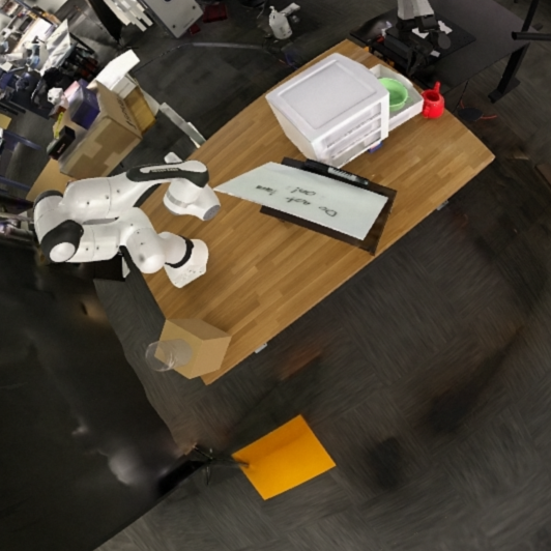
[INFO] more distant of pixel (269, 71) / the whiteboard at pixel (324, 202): pixel (269, 71)
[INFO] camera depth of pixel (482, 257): 1.52 m
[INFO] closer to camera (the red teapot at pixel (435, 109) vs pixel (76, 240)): pixel (76, 240)
